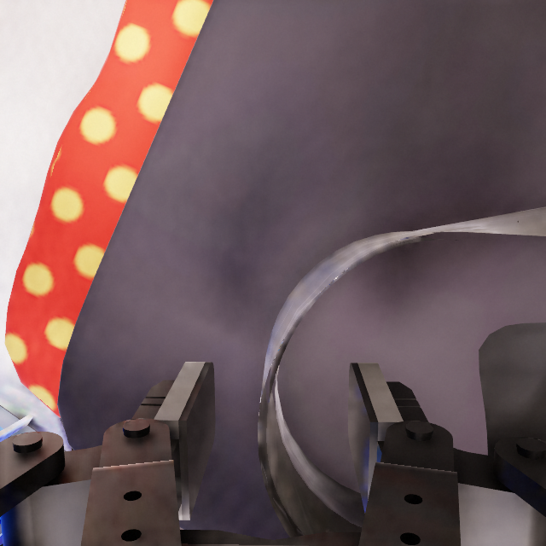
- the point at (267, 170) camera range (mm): 198
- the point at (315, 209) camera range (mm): 198
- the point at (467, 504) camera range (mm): 108
